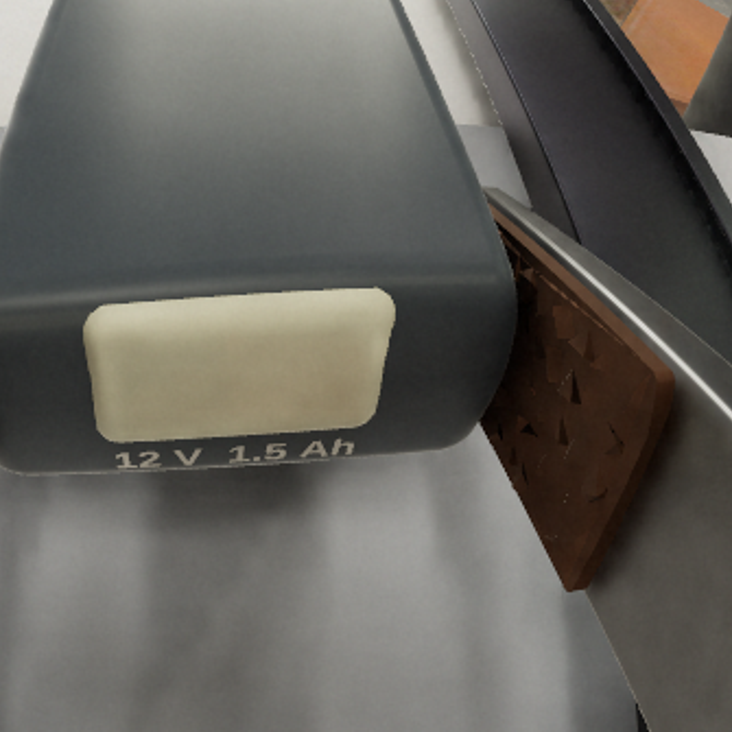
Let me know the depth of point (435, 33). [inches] Depth: 7.5 inches.
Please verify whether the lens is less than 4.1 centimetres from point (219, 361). no
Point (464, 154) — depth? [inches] Its depth is about 2.9 inches.
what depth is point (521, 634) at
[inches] Depth: 3.8 inches.
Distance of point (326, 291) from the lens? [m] 0.061 metres, roughly.
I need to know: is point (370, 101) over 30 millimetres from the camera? yes
